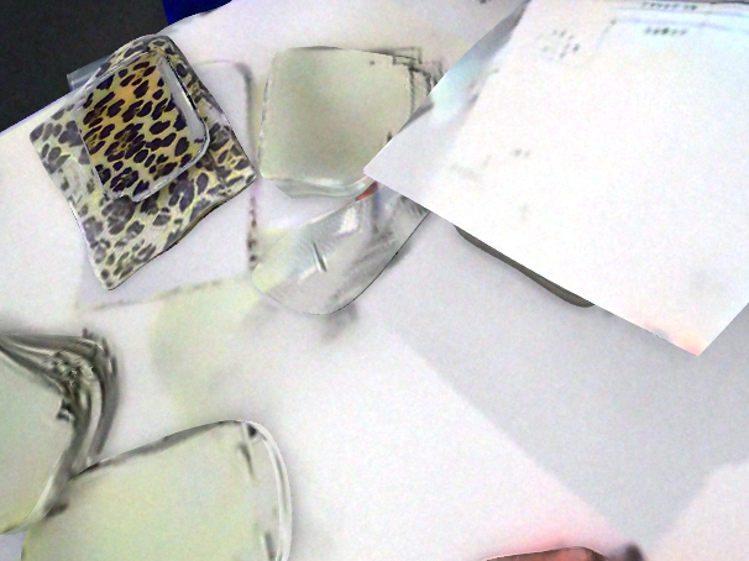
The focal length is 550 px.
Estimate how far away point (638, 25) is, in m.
0.330
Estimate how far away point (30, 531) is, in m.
0.464
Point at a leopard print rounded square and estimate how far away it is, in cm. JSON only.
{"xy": [131, 132], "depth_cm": 55.4}
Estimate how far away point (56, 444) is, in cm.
46.0
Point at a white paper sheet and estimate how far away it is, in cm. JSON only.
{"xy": [586, 106], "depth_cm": 32.8}
